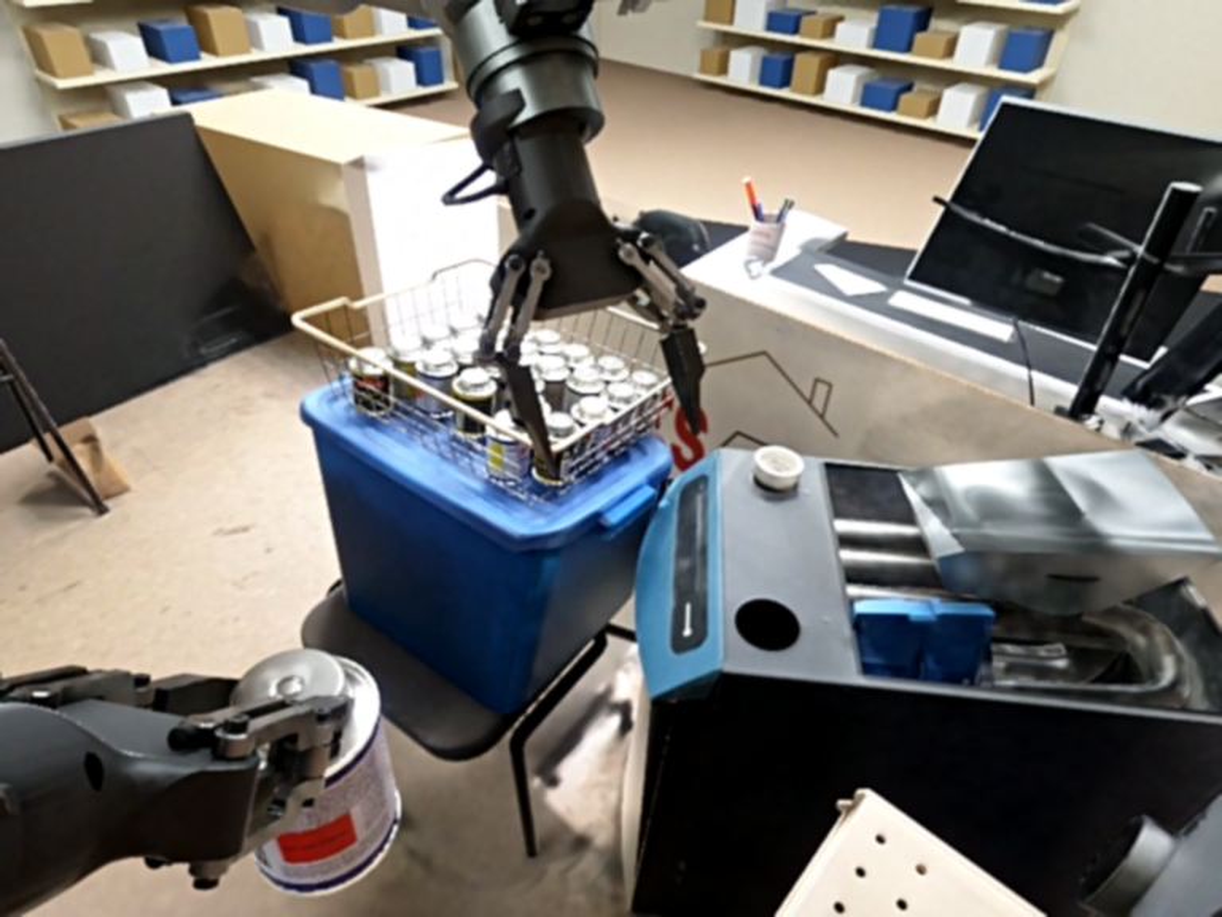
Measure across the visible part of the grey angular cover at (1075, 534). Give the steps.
Physical size ~ 38.5 cm
Opposite edges: (927, 547), (1202, 523)
Size in the image = sqrt((1202 - 927)**2 + (547 - 523)**2) = 276 px
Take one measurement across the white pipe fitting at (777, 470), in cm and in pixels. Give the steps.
Physical size ~ 7.5 cm
Opposite edges: (752, 462), (798, 478)
Size in the image = sqrt((798 - 752)**2 + (478 - 462)**2) = 49 px
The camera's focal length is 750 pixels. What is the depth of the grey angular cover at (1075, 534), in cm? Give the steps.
Distance = focal length * physical size / size in the image = 750 * 38.5 / 276 = 104.6 cm
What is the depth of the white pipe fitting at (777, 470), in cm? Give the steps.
Distance = focal length * physical size / size in the image = 750 * 7.5 / 49 = 114.8 cm
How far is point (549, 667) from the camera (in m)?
1.289
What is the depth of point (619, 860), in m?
1.518
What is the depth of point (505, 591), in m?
1.117
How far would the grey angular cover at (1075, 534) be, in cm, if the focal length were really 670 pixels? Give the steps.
Distance = focal length * physical size / size in the image = 670 * 38.5 / 276 = 93.5 cm
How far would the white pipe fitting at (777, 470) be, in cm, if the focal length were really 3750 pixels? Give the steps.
Distance = focal length * physical size / size in the image = 3750 * 7.5 / 49 = 574.0 cm
